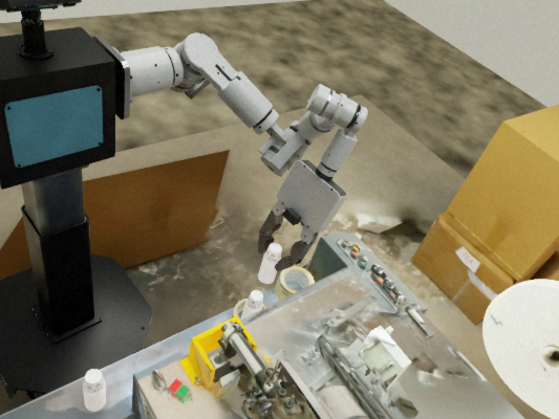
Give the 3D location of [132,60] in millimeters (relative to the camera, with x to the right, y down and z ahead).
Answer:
(-364, -370, 1228)

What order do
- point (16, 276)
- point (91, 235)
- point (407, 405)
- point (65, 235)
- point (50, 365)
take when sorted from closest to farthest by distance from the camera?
point (407, 405), point (65, 235), point (50, 365), point (16, 276), point (91, 235)

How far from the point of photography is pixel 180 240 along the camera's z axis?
246.3cm

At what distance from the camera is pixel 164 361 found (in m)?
1.093

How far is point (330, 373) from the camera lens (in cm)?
114.5

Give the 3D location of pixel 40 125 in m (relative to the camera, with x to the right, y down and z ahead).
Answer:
(-0.530, -0.187, 1.100)

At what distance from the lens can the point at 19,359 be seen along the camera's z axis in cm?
162.2

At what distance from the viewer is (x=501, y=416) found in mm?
1185

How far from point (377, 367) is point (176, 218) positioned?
1.683 metres

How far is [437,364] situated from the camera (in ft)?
4.104

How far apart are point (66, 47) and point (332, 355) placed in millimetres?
920

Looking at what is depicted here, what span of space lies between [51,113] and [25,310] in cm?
94.6

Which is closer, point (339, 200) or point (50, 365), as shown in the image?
point (339, 200)

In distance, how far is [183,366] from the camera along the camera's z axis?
43.16 inches

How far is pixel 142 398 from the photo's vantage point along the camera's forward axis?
1.059m

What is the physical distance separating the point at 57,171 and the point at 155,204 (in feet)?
4.537

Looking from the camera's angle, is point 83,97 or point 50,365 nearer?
point 83,97

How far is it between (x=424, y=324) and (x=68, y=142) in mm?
995

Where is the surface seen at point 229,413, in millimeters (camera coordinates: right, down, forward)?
(-106, 431, 1046)

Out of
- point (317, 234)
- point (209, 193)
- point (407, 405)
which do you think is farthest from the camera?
point (209, 193)

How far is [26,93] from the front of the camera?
1035 millimetres

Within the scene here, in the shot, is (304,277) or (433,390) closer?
(433,390)

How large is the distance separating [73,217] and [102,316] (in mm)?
554
